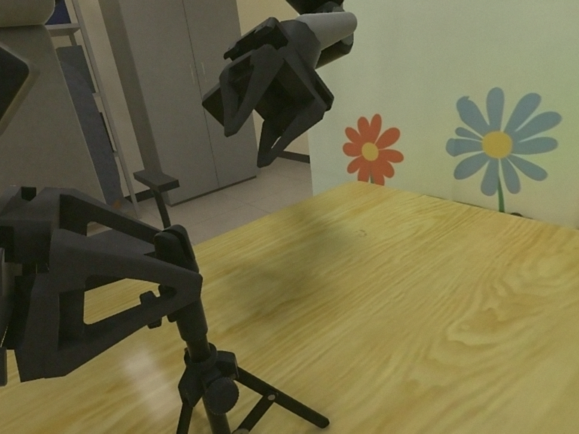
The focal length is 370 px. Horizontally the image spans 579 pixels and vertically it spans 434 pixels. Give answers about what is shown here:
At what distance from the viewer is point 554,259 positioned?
490mm

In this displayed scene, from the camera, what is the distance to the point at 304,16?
367 millimetres

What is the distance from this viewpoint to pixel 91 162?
53.1 centimetres

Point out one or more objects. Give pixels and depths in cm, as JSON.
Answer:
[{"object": "black tabletop tripod", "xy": [212, 374], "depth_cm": 24.6}]

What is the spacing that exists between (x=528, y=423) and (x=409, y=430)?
89 millimetres

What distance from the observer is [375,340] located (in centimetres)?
38.8

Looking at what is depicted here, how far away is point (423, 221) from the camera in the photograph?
0.625m

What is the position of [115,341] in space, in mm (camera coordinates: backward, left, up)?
(-178, 87, -62)

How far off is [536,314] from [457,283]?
0.270ft

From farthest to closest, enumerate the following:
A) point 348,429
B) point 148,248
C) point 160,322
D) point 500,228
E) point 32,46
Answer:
point 148,248 > point 500,228 > point 32,46 > point 348,429 > point 160,322

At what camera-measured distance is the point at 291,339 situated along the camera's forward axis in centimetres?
40.0

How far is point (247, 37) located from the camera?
33.4 cm

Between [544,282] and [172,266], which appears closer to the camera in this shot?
[172,266]

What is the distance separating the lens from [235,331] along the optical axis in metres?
0.419

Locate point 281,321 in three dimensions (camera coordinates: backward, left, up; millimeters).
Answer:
(-429, 10, -121)

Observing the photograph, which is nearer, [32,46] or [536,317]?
[536,317]

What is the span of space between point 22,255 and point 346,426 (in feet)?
0.884

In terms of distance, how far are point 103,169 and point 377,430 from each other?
1.342 metres
